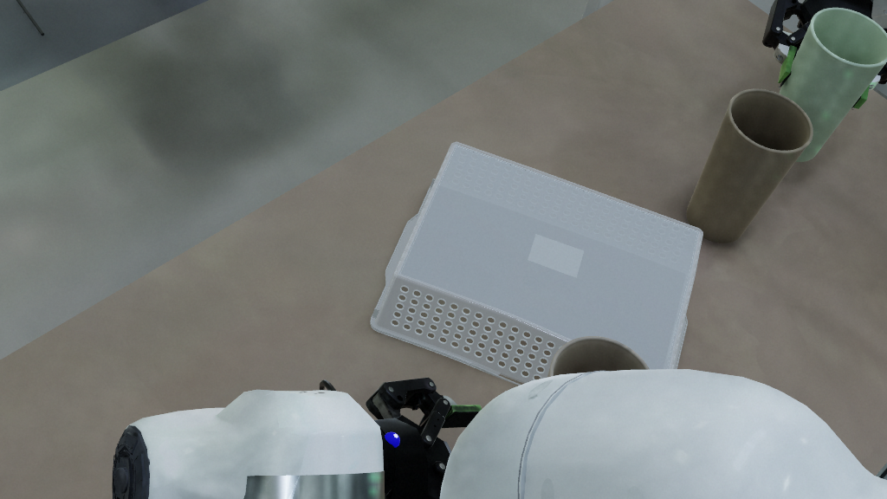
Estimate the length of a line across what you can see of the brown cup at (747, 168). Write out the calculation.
Actual span ≈ 7.8 cm
Edges: (713, 143), (775, 189)
Apparent span = √((775 - 713)² + (189 - 143)²) = 77 px
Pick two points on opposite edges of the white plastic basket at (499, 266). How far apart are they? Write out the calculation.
Actual span ≈ 27.9 cm
Edges: (402, 232), (685, 334)
Apparent span = √((685 - 402)² + (334 - 232)²) = 301 px
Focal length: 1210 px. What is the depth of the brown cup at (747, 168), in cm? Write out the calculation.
Distance = focal length × actual span / apparent span = 1210 × 7.8 / 77 = 122.6 cm
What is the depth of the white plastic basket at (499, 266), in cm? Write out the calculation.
Distance = focal length × actual span / apparent span = 1210 × 27.9 / 301 = 112.2 cm
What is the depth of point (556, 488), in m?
0.509
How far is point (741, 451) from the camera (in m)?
0.467
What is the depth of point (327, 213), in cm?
123.3
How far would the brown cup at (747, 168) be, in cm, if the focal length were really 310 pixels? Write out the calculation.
Distance = focal length × actual span / apparent span = 310 × 7.8 / 77 = 31.4 cm
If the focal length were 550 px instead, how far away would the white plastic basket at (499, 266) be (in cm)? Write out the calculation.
Distance = focal length × actual span / apparent span = 550 × 27.9 / 301 = 51.0 cm
